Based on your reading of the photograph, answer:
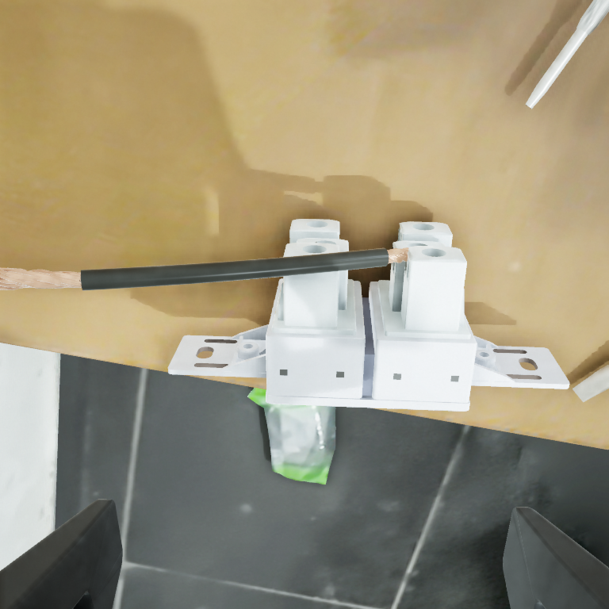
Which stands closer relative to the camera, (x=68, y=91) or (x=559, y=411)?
(x=68, y=91)

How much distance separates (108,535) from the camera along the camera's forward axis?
0.103 m

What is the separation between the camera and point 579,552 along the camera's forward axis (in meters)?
0.087

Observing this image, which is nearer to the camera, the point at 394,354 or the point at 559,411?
the point at 394,354

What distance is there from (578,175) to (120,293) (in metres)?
0.126

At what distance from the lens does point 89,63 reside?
150mm

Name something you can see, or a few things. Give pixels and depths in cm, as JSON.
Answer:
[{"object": "short black wire", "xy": [133, 277], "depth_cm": 12.0}, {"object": "clear tester screwdriver", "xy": [596, 5], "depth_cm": 13.3}, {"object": "white socket module", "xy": [384, 367], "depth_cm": 14.0}]

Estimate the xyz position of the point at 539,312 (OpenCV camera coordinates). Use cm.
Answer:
(6.5, 0.2, 17.2)

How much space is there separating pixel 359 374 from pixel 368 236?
42mm

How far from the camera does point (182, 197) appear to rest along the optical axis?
0.163 meters

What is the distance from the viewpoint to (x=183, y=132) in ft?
0.511

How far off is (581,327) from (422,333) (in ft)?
0.204

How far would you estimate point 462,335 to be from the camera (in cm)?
13.8

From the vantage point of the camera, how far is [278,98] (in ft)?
0.497

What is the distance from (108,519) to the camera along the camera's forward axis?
0.103 meters

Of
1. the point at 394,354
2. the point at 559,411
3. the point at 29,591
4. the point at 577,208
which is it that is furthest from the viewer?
the point at 559,411

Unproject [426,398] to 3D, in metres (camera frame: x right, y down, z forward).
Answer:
(0.028, 0.022, 0.143)

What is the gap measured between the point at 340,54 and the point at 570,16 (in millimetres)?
53
